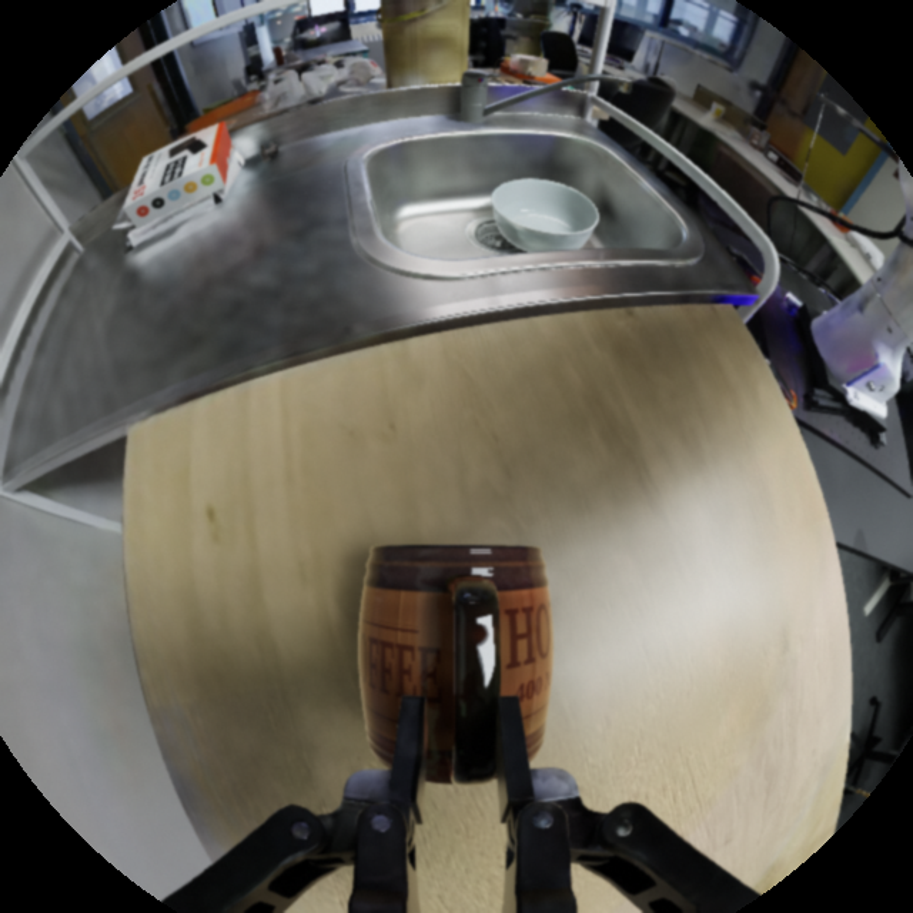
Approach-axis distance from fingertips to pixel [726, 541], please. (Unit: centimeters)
12.9 centimeters

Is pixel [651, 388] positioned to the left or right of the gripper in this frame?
right

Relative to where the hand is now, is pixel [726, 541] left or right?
right

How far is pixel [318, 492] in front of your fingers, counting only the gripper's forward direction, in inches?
5.9 inches

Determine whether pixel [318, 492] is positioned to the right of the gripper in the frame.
no

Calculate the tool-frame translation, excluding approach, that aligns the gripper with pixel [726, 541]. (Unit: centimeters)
right by 20.9 centimeters / down by 1.8 centimeters

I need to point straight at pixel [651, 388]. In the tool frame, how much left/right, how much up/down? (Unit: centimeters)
right by 15.8 centimeters / up by 8.8 centimeters

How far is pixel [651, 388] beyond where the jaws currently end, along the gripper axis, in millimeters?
201 millimeters

